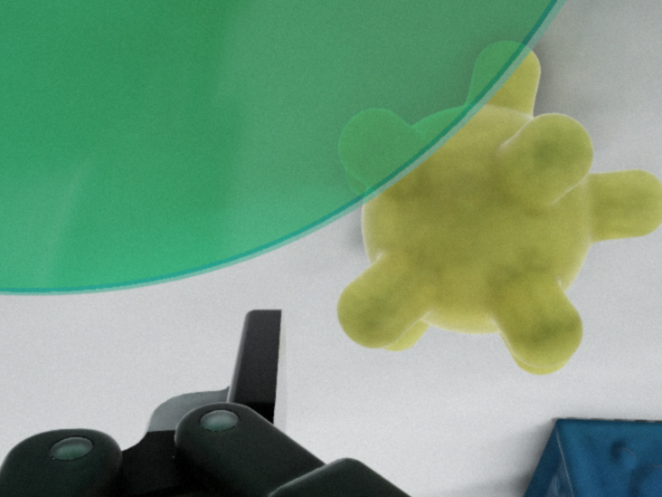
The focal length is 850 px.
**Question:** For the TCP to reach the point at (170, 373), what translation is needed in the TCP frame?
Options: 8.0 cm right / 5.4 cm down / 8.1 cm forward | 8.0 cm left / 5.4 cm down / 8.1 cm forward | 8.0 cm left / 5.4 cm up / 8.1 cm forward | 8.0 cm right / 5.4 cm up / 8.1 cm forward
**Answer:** 8.0 cm left / 5.4 cm down / 8.1 cm forward

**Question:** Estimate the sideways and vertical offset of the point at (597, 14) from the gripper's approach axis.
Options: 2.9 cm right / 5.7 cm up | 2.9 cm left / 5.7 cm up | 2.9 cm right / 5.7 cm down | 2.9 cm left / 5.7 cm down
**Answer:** 2.9 cm right / 5.7 cm up

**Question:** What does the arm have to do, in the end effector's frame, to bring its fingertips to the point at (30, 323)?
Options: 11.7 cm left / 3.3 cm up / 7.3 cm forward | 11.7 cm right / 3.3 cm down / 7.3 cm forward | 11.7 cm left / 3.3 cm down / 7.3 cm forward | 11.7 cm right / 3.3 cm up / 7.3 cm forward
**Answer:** 11.7 cm left / 3.3 cm down / 7.3 cm forward

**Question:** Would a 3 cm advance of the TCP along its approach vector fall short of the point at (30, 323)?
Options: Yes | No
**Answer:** Yes

